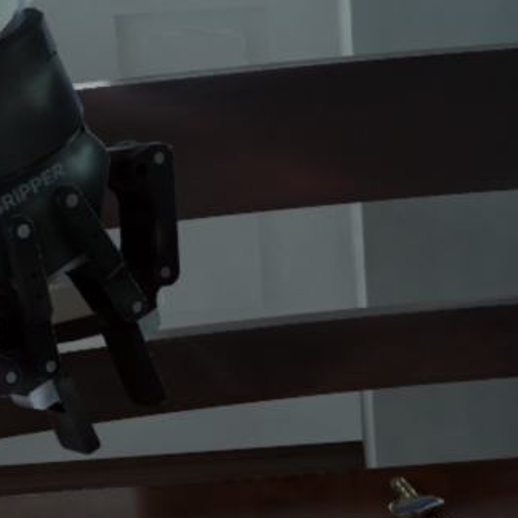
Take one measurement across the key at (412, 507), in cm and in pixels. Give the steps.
Physical size: about 2.2 cm
Endpoints: (389, 507), (437, 507)
Size in pixels = 437 - 389 = 48 px
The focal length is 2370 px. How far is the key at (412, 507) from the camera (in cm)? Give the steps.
Depth = focal length * physical size / size in pixels = 2370 * 2.2 / 48 = 108.6 cm
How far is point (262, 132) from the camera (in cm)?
121.2
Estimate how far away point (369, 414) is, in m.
2.965
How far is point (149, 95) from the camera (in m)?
1.209
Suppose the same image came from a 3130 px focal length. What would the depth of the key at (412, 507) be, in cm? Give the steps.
Depth = focal length * physical size / size in pixels = 3130 * 2.2 / 48 = 143.5 cm
